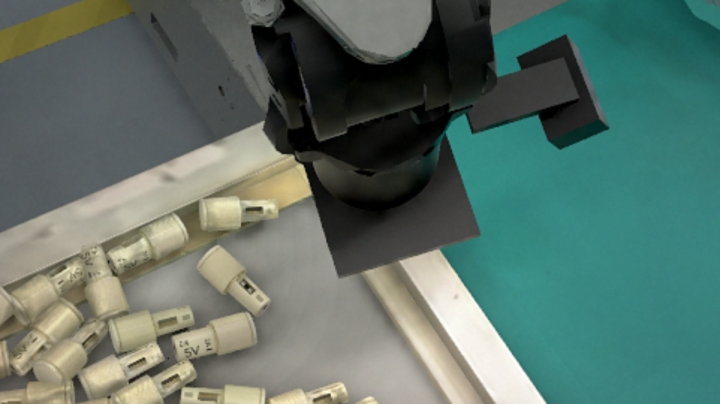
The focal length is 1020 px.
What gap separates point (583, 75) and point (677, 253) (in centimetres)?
25.5

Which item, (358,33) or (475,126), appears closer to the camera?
(358,33)

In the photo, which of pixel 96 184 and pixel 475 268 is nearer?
pixel 475 268

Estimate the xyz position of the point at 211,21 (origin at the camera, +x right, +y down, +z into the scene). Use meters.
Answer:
(-0.187, -0.227, 1.286)

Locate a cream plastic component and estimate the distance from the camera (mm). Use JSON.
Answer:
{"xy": [198, 340], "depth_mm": 553}

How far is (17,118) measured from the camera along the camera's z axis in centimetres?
143.9

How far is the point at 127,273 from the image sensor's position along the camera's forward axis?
57.5 centimetres

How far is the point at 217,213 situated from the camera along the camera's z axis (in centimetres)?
58.4

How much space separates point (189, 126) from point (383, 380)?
970mm

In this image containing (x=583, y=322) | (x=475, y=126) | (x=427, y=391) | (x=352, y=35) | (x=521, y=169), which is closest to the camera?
(x=352, y=35)

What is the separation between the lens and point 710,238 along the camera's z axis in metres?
0.678

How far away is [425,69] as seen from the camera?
32.2 centimetres

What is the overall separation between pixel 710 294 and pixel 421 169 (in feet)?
1.037

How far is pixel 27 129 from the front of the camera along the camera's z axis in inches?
56.46

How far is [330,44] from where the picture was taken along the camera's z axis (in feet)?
1.028

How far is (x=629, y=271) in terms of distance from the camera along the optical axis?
0.653 meters

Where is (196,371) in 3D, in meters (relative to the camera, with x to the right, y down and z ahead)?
(-0.090, 0.094, 0.560)

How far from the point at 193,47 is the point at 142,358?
863 millimetres
